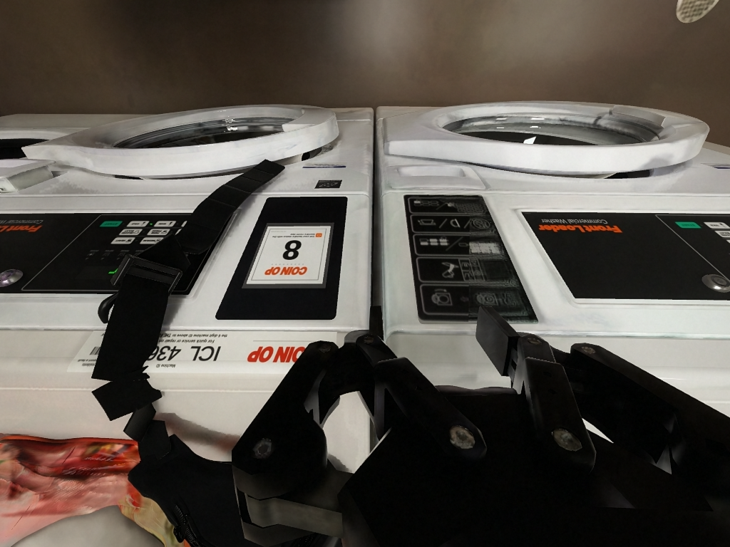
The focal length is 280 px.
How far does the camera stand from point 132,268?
22.2cm

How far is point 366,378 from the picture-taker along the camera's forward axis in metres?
0.119

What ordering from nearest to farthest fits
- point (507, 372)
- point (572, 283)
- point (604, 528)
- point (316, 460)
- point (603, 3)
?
point (604, 528) → point (316, 460) → point (507, 372) → point (572, 283) → point (603, 3)

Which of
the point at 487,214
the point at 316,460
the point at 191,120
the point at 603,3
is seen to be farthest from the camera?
the point at 603,3

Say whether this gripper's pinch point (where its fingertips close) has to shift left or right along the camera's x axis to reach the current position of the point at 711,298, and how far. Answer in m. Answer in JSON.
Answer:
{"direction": "right", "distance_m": 0.286}

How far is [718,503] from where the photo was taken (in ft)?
0.216

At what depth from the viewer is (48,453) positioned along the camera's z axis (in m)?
0.302

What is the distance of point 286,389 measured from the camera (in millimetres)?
91

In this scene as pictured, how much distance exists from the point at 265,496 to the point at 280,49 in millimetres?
1280

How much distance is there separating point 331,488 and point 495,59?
4.311ft

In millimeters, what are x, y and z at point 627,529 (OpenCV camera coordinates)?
(34, 33, 36)

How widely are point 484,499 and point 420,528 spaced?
0.62 inches

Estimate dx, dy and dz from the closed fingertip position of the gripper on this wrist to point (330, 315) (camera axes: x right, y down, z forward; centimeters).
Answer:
(-6.9, 1.0, 8.0)

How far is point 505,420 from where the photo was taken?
0.082 meters

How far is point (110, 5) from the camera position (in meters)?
0.927

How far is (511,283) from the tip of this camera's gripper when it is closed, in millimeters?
149

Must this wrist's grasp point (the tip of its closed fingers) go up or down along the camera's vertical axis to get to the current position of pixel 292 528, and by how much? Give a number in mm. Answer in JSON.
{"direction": "down", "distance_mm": 39}

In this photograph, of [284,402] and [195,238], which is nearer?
[284,402]

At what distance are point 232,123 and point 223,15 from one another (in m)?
0.479

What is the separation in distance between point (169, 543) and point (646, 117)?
108.2 centimetres

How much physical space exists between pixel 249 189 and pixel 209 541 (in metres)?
0.370

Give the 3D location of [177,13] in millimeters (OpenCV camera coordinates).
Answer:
(-628, -874, 934)

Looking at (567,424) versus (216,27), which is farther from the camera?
(216,27)

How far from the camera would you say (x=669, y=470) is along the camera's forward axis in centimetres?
7.5

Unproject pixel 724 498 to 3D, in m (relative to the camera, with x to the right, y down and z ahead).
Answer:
(0.087, 0.054, 0.067)

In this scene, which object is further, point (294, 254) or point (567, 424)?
point (294, 254)

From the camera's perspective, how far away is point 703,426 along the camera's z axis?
2.99 inches
